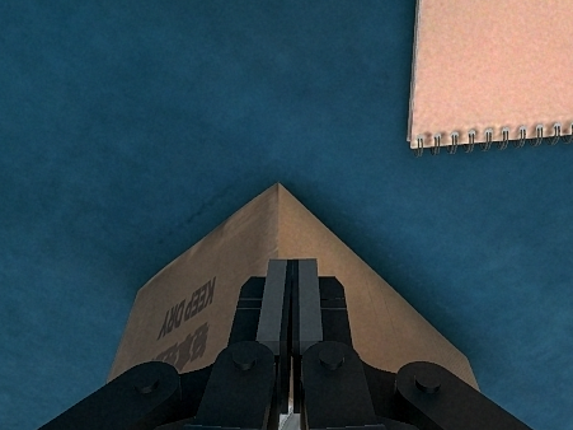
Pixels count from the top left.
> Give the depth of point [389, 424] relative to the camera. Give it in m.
about 0.089 metres
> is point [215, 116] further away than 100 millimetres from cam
yes
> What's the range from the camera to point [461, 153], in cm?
about 27.5 centimetres
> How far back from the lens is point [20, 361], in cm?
about 37.7 centimetres
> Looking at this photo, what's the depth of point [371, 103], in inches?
about 10.1 inches
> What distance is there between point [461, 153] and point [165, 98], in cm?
about 17.0 centimetres
